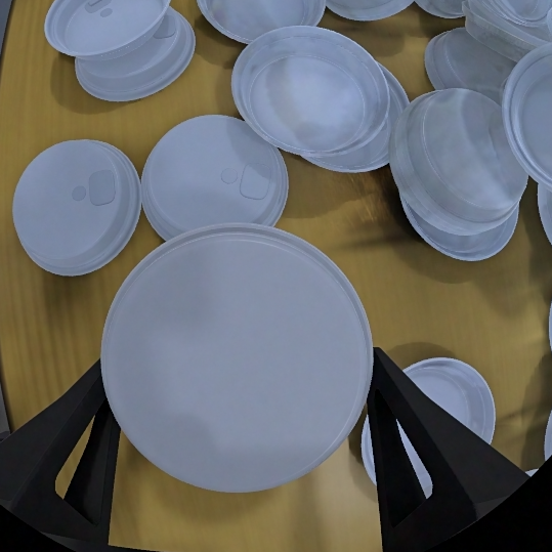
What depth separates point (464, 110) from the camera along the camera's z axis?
0.181m

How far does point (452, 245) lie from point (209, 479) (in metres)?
0.191

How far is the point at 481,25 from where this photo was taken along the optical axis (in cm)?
18.7

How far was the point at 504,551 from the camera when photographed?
0.013m

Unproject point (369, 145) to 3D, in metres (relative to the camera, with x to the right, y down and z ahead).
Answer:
(0.056, -0.078, 0.223)

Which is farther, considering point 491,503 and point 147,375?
point 147,375

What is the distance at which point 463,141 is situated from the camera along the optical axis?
0.179 m

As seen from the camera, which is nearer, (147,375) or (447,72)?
(147,375)

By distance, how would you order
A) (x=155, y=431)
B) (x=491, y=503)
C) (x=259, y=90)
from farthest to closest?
(x=259, y=90), (x=155, y=431), (x=491, y=503)

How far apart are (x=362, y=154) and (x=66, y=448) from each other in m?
0.209

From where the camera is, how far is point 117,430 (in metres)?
0.123

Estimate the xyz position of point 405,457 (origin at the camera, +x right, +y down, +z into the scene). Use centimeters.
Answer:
(4.4, 6.1, 11.9)

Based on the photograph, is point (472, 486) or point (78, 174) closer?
point (472, 486)

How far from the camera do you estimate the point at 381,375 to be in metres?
0.123

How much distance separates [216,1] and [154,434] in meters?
0.254

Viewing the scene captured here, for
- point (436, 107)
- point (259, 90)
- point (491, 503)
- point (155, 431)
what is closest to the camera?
point (491, 503)

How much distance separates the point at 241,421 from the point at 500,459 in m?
0.067

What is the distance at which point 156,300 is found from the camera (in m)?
0.099

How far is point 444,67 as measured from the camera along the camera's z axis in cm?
22.0

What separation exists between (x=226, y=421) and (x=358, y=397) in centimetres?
3.5

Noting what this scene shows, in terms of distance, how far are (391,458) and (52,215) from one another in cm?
20.1

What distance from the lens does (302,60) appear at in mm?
206

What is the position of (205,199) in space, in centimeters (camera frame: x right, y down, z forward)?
(-3.6, -4.0, 19.8)
